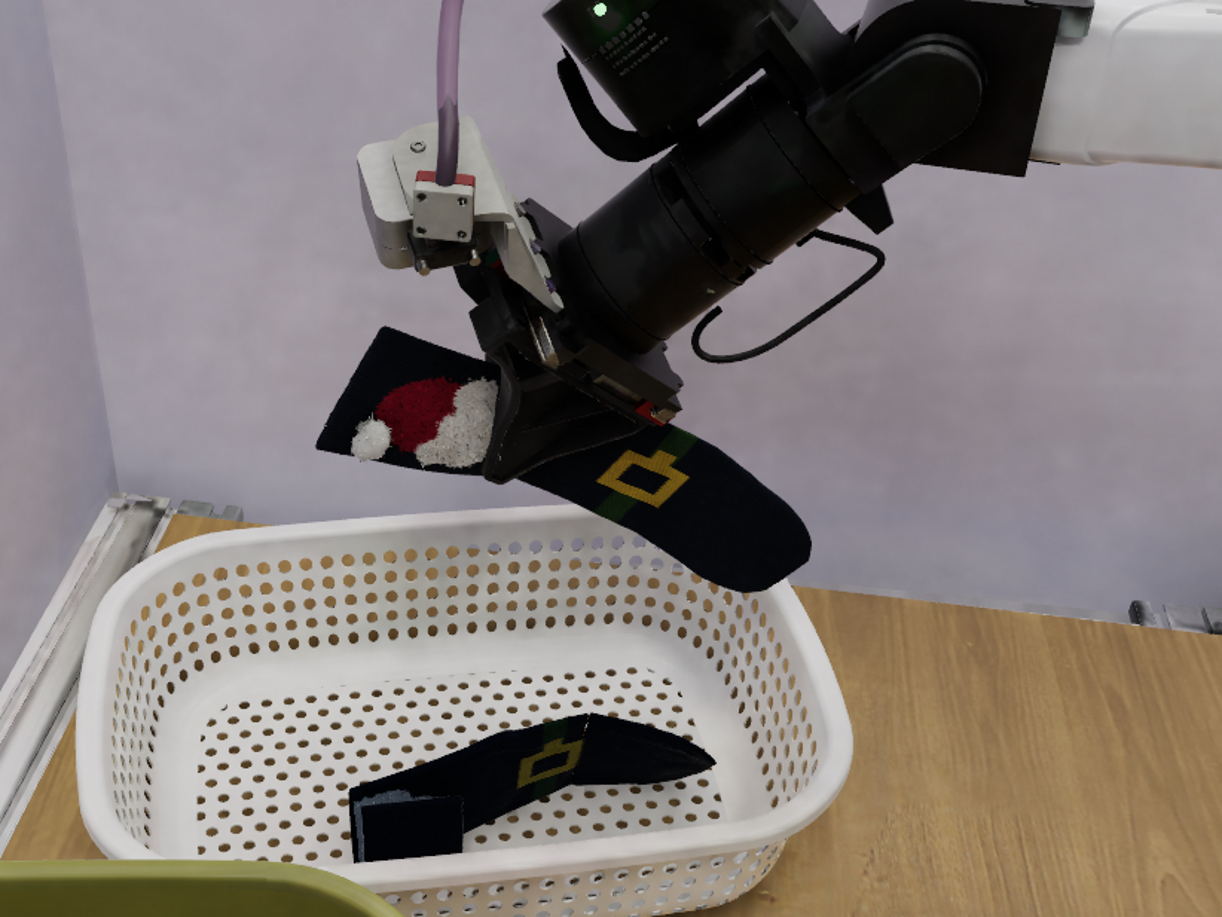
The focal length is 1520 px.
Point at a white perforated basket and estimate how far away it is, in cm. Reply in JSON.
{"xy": [576, 653], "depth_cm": 86.9}
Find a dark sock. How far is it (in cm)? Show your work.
Location: (500, 781)
Edge pixels: (350, 835), (663, 731)
Span in the image = sqrt((663 - 350)^2 + (835 - 731)^2) = 330 px
Physical span ≈ 15.8 cm
Depth = focal length * physical span / span in the image = 1520 * 15.8 / 330 = 72.8 cm
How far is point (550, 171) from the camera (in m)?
0.85
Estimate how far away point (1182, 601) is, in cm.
98.0
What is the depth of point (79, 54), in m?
0.83
